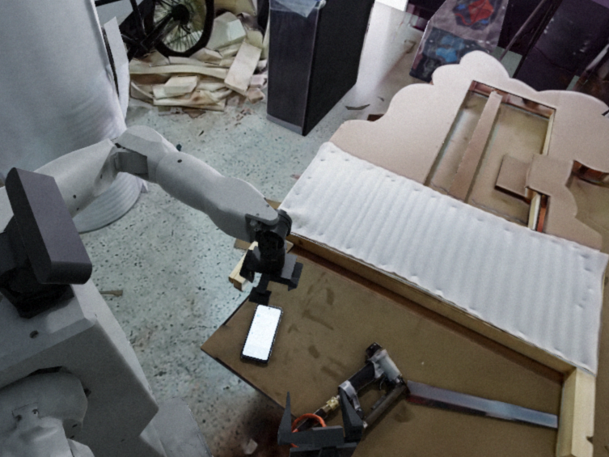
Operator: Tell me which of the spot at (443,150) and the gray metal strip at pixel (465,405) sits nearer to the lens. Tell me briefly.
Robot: The gray metal strip at pixel (465,405) is in front.
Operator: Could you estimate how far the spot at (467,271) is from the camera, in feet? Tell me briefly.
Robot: Roughly 4 ft from the viewpoint.
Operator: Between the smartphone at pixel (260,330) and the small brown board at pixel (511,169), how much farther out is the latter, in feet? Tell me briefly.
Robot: 2 ft, approximately.
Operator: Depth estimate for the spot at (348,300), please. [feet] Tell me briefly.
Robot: It's roughly 4 ft from the lens.
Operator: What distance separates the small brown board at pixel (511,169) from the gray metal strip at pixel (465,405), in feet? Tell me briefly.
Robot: Best guess: 3 ft.
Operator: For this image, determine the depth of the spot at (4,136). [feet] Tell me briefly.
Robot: The depth is 6 ft.
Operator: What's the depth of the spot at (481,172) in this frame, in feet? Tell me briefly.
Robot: 6 ft, roughly.
